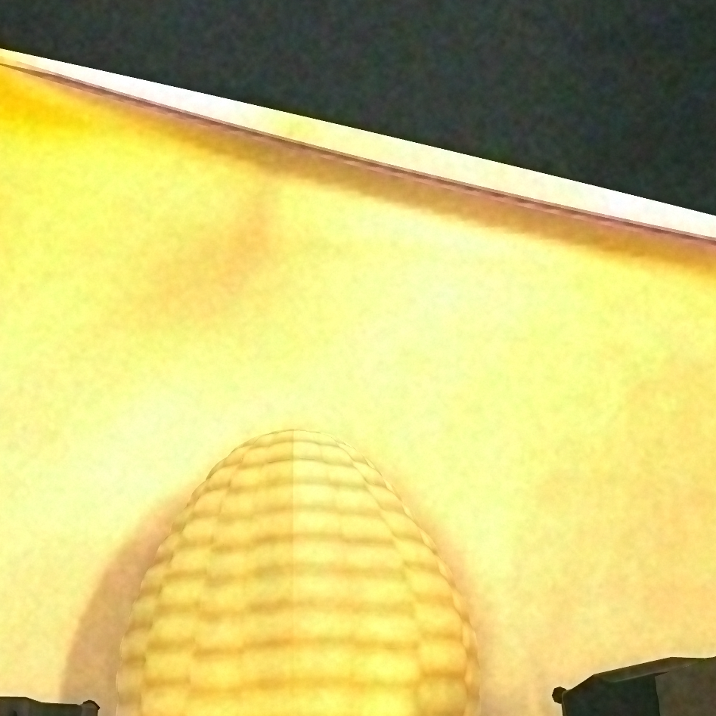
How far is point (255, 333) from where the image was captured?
6.24 inches

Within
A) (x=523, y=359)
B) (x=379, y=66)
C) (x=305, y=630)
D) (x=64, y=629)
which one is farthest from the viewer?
(x=379, y=66)

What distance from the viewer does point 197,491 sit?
116 mm

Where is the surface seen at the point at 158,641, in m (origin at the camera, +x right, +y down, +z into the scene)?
(-0.021, 0.030, 0.105)

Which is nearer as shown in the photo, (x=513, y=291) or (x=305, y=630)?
(x=305, y=630)

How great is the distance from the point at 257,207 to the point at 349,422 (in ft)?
0.14

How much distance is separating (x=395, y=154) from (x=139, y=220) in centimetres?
4.4

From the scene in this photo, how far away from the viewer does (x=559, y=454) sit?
15.0cm

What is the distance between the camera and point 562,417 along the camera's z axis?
0.15 meters

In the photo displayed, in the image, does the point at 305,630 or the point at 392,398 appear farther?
the point at 392,398

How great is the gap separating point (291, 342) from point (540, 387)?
3.9 centimetres

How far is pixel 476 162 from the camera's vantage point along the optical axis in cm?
16.4

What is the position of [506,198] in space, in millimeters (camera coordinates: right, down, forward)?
(24, -26, 163)

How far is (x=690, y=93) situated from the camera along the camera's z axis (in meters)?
0.19

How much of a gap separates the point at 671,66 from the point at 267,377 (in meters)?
0.10

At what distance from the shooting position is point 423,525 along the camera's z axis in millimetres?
144

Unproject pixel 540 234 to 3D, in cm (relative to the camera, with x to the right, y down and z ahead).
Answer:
(3.0, -2.1, 16.8)

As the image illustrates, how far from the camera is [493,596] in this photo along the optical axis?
140 millimetres

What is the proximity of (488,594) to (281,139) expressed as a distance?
0.08 m

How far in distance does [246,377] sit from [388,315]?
0.03m

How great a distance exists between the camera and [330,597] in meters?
0.10

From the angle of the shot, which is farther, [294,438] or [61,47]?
[61,47]

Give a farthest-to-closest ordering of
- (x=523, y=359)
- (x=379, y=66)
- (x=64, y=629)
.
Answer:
(x=379, y=66)
(x=523, y=359)
(x=64, y=629)
